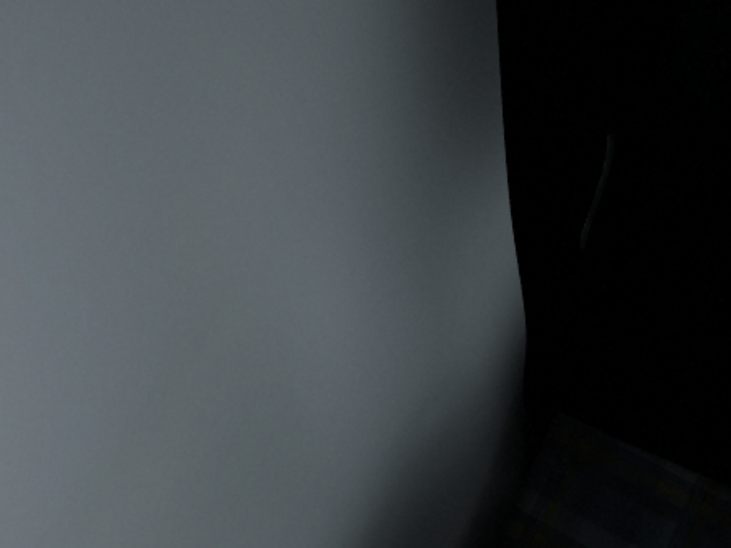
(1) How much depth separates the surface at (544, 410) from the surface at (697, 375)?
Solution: by 0.33 meters
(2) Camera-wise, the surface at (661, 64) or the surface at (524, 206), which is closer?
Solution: Looks like the surface at (661, 64).
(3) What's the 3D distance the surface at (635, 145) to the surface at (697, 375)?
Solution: That's roughly 0.53 meters.
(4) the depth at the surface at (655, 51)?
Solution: Estimated at 1.00 meters.
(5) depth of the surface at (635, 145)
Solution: Its depth is about 1.18 meters.
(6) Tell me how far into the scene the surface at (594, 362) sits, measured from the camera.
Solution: Roughly 1.64 meters.
